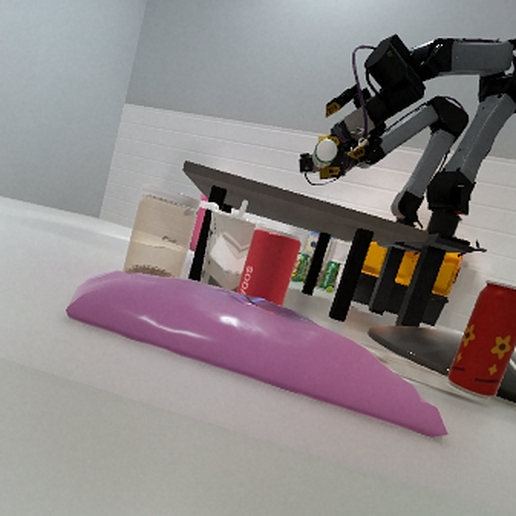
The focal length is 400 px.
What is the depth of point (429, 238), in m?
0.88
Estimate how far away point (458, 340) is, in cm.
67.0
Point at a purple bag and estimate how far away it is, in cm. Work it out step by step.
Location: (170, 320)
Opposite edges: (83, 281), (417, 391)
Span in pixels = √((417 − 83)² + (391 − 281)²) = 352 px
Real span ≈ 32.7 cm
Distance = focal length × real span / span in pixels = 400 × 32.7 / 352 = 37.2 cm
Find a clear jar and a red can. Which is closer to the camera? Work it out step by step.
Clear jar: pixel (149, 239), depth ≈ 56.9 cm
Red can: pixel (493, 333), depth ≈ 48.0 cm
Comparison: 48.0 < 56.9
Closer to the camera: red can
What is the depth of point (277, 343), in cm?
35.2
